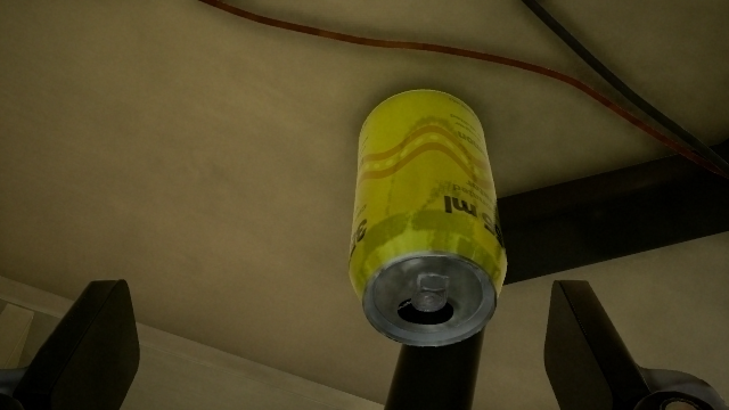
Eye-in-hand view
Prompt: Is the yellow drink can at (408, 150) nearer the camera than the red mouse cable at (655, 134) is? (yes/no)
Response: Yes.

Prompt: which one is more distant the keyboard cable at (533, 7) or the surface at (14, 358)
Answer in a sentence.
Response: In this photo, of the keyboard cable at (533, 7) and the surface at (14, 358), the more distant one is the surface at (14, 358).

Prompt: closest to cam between the surface at (230, 339) and the surface at (288, 107)? Answer in a sentence.
Response: Comparing the surface at (230, 339) with the surface at (288, 107), the nearer to the camera is the surface at (288, 107).

Prompt: Is it more than 20 inches from the camera to the surface at (308, 283)? (yes/no)
Response: No.

Prompt: Okay, the surface at (207, 368) versus the surface at (410, 101): which one's closer to the camera? Answer in a sentence.
Response: Weighing the surface at (207, 368) against the surface at (410, 101) for camera distance, the nearer is the surface at (410, 101).

